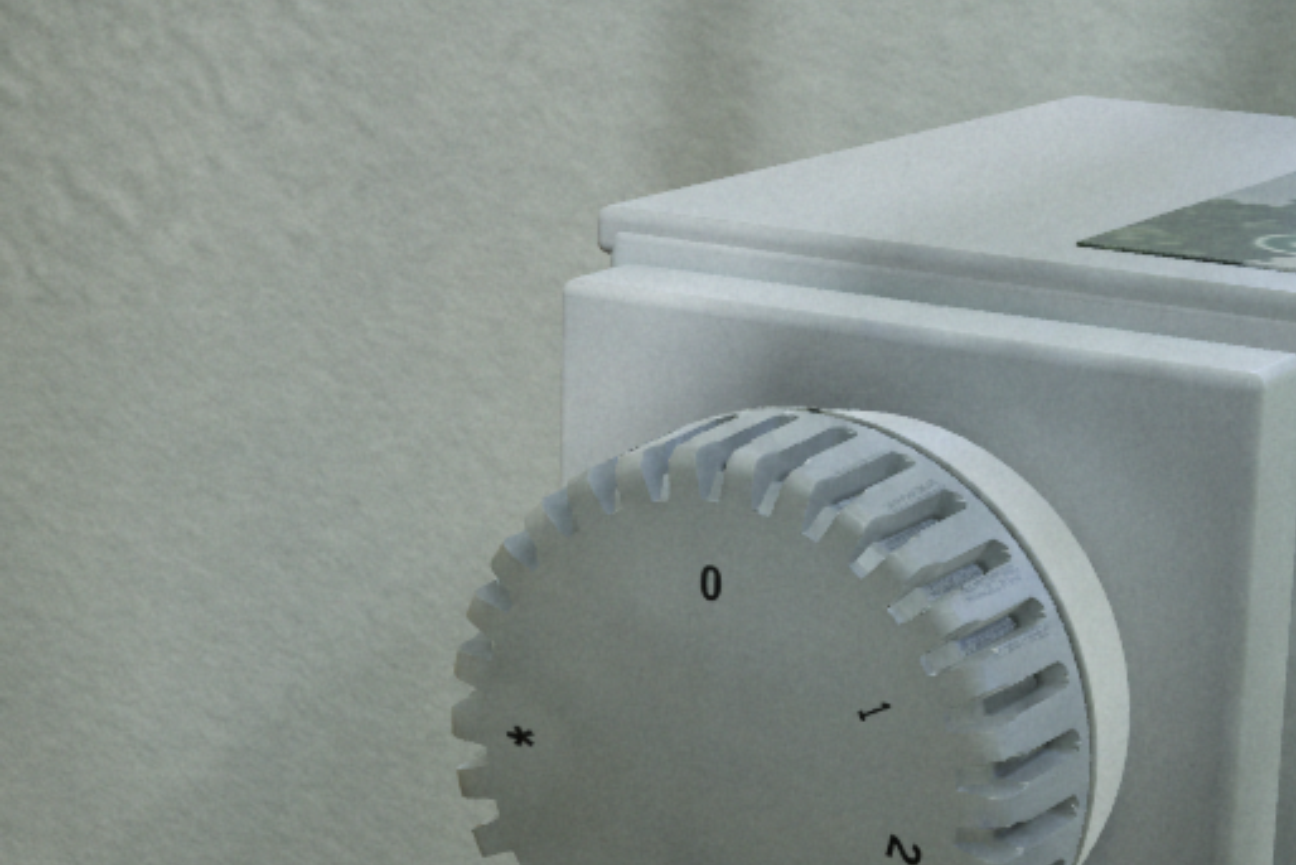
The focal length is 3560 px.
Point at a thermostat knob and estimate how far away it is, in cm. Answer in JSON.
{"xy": [863, 805], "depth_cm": 31.7}
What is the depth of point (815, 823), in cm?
32.0
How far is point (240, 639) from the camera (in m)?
0.568
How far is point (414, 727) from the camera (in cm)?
55.5
